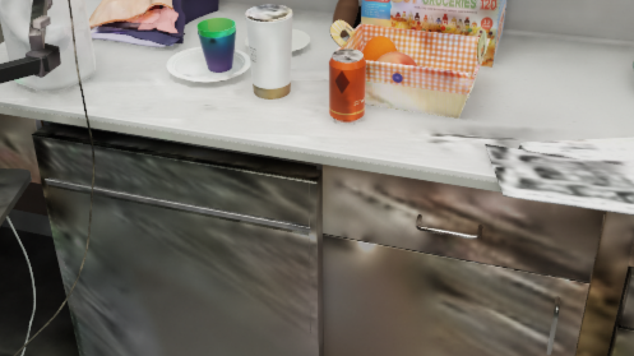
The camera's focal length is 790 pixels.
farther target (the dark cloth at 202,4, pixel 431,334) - the dark cloth at 202,4
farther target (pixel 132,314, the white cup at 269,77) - pixel 132,314
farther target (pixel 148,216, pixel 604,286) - pixel 148,216
